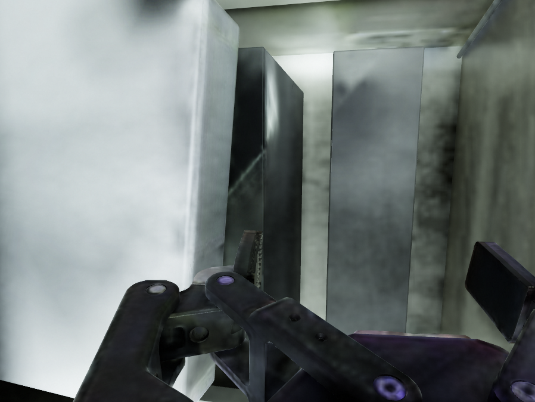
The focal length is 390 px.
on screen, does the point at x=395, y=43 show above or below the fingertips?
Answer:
The point at x=395, y=43 appears above the fingertips in the image.
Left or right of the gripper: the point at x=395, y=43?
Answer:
Right, no doubt.
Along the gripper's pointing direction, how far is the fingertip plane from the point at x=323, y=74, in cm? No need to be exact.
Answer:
Still 32 centimetres.
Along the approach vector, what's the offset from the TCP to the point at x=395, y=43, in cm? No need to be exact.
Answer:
29 centimetres more.
